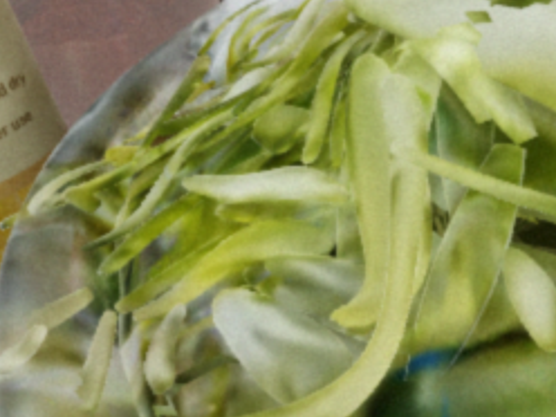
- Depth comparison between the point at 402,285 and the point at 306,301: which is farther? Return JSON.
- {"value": "point at 306,301"}
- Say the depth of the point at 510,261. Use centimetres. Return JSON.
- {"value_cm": 8.4}
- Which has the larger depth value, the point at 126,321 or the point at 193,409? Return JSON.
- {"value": "point at 126,321"}
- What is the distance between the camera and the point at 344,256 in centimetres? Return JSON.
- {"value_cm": 10.5}
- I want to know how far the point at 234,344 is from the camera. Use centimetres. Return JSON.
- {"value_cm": 10.2}
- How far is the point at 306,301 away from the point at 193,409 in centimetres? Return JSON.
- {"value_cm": 3.0}
